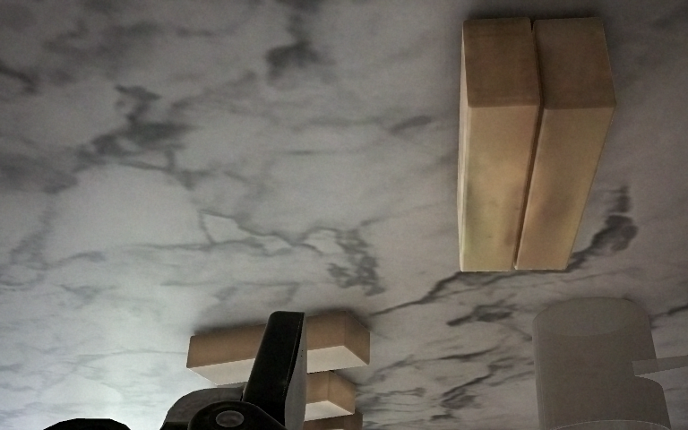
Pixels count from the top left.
Question: Tell me the distance between the spot at (130, 285) and the wooden block located at (489, 70).
A. 0.267 metres
B. 0.185 metres
C. 0.386 metres
Answer: B. 0.185 metres

Question: Find the distance between the spot at (130, 285) and the camera.
A. 0.195 metres
B. 0.720 metres
C. 0.301 metres
D. 0.466 metres
Answer: C. 0.301 metres

Question: What's the camera's distance to the wooden block located at (489, 70)?
A. 0.166 metres
B. 0.111 metres
Answer: A. 0.166 metres

